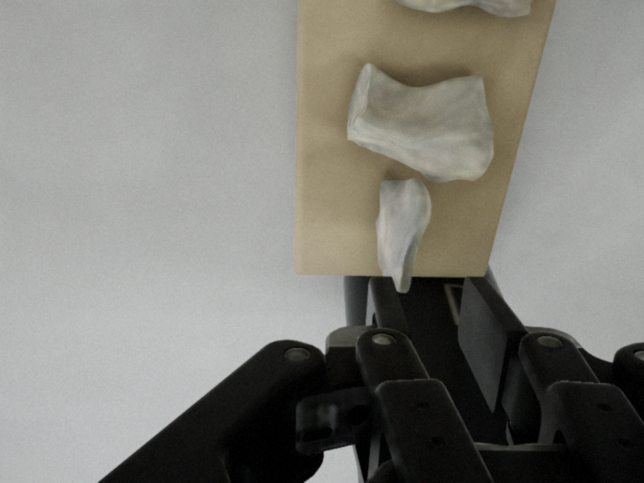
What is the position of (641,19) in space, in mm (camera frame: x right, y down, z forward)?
(129, -89, 233)

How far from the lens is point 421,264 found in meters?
0.22

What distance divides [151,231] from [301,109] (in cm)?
13.1

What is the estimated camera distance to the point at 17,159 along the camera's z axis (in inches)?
10.29

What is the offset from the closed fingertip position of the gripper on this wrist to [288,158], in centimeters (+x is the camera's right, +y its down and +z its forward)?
(-4.5, -5.7, 9.3)

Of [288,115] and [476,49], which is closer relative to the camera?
[476,49]

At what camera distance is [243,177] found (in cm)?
26.9

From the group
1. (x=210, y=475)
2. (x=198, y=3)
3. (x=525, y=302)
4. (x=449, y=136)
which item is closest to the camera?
(x=210, y=475)

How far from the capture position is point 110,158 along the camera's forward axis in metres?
0.26

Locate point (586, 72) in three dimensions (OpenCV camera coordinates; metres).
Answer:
(0.112, -0.072, 0.245)

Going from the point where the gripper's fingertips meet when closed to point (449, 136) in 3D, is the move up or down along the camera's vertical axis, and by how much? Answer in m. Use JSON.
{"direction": "up", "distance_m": 0.048}

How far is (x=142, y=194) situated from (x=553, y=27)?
0.19 m

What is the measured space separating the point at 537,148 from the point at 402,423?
20.6 cm

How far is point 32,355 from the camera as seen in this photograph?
332mm

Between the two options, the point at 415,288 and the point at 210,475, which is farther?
the point at 415,288

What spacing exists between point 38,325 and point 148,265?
0.08 m

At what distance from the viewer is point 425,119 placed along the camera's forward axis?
167 millimetres

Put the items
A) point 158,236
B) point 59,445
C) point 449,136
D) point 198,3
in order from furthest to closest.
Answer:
point 59,445 → point 158,236 → point 198,3 → point 449,136

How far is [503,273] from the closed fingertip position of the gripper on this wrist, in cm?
15.0

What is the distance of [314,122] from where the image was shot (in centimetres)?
18.9

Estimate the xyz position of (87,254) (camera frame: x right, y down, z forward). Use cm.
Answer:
(-11.9, 0.7, 29.2)

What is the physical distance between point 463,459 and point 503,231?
0.22 metres

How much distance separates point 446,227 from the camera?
0.21 meters

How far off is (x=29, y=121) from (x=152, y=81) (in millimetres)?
58

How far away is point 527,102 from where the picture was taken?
18.7 cm

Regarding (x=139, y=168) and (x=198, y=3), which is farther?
(x=139, y=168)

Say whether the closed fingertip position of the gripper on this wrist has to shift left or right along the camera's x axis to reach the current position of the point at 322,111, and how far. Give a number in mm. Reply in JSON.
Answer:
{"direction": "left", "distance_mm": 30}
